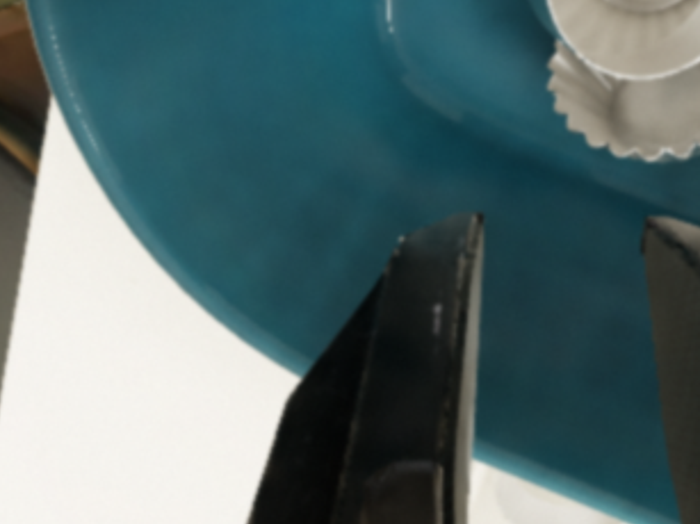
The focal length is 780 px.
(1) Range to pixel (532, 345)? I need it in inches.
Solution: 7.4 in
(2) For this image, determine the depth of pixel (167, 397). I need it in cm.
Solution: 35.1 cm
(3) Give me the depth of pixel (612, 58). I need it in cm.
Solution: 16.8 cm
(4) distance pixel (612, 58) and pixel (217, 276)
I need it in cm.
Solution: 10.0 cm
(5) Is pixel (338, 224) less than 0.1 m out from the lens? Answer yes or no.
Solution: No
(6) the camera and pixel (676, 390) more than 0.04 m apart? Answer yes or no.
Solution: Yes
